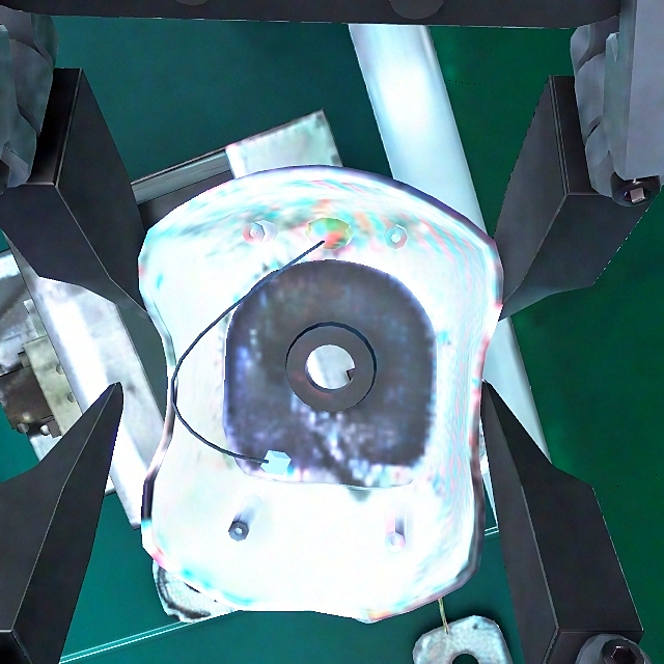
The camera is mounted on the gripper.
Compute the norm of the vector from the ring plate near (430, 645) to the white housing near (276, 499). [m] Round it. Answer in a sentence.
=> The direct distance between the ring plate near (430, 645) and the white housing near (276, 499) works out to 0.33 m.
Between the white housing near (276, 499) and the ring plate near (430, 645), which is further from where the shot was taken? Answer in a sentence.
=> Looking at the ring plate near (430, 645) and the white housing near (276, 499), the one further back is the ring plate.
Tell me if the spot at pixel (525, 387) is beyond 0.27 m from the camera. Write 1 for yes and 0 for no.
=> 1
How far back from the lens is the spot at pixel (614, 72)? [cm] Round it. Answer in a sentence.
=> The distance between the lens and the spot at pixel (614, 72) is 7 cm.
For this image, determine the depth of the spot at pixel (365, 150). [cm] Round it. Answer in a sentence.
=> In camera coordinates, the spot at pixel (365, 150) has a depth of 41 cm.
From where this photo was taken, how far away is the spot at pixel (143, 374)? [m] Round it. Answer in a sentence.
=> Measured from the camera, the spot at pixel (143, 374) is 0.28 m away.
